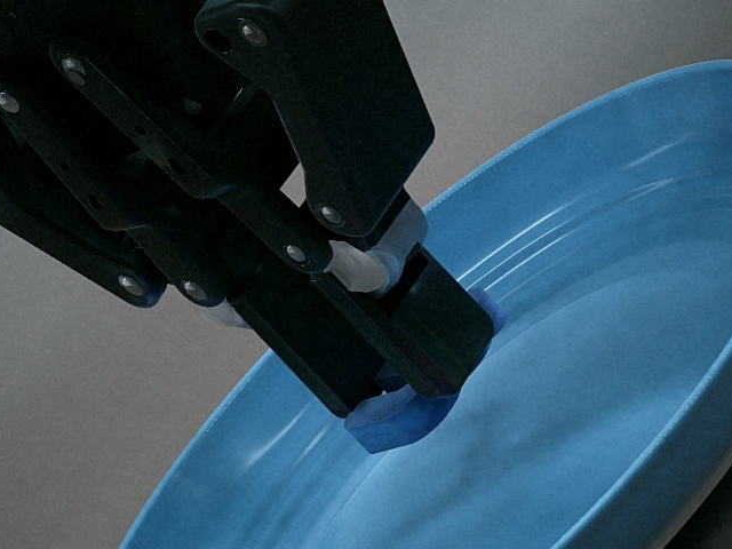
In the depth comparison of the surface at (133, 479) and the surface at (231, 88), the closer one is the surface at (231, 88).
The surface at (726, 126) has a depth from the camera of 69 centimetres.
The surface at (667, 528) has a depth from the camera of 58 centimetres.
